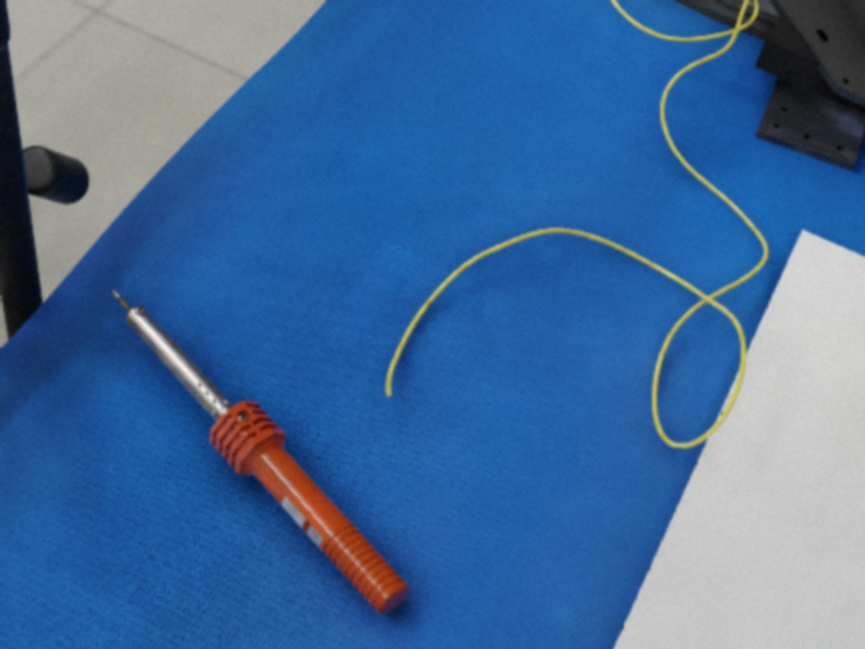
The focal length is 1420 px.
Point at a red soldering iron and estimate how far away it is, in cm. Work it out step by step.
Location: (379, 585)
Edge pixels: (232, 466), (278, 425)
Apparent span = sqrt((278 - 232)^2 + (466 - 425)^2) = 62 px
Physical span: about 2.6 cm
Distance = focal length * physical span / apparent span = 1420 * 2.6 / 62 = 59.5 cm
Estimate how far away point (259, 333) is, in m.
0.674
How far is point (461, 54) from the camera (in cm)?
82.8
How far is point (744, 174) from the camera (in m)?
0.808
